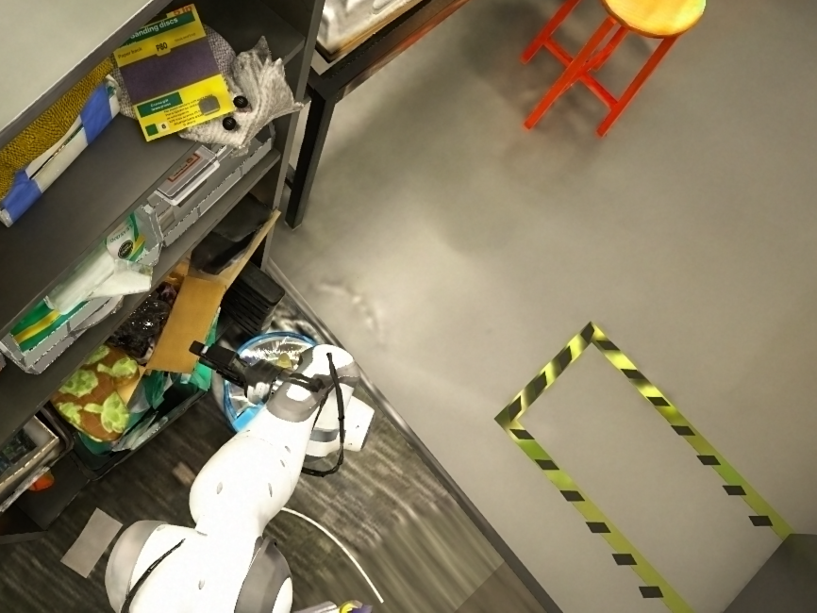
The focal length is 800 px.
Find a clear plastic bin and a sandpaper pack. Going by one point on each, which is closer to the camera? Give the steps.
Clear plastic bin: pixel (52, 339), depth ≈ 115.8 cm
Sandpaper pack: pixel (171, 95), depth ≈ 102.3 cm
Depths: 102.3 < 115.8
Answer: sandpaper pack
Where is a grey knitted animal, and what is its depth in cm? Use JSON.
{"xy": [243, 75], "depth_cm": 101.7}
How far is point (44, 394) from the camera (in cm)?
127.6
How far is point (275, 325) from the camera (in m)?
2.482
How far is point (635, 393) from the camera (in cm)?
257.2
